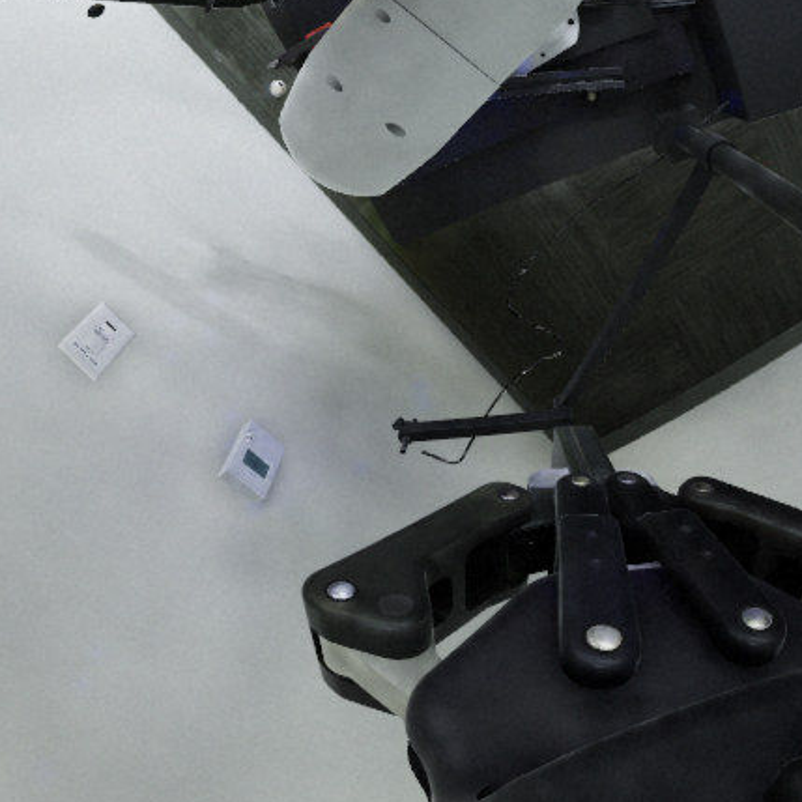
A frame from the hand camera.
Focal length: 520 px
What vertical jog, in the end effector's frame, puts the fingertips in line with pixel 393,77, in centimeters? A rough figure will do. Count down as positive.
-16

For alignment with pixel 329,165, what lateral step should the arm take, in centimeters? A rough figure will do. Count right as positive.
-12

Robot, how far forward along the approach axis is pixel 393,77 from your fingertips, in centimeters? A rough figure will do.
13

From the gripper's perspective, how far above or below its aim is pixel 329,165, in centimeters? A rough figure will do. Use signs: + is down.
-11

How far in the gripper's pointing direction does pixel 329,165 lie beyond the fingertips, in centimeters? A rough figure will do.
15

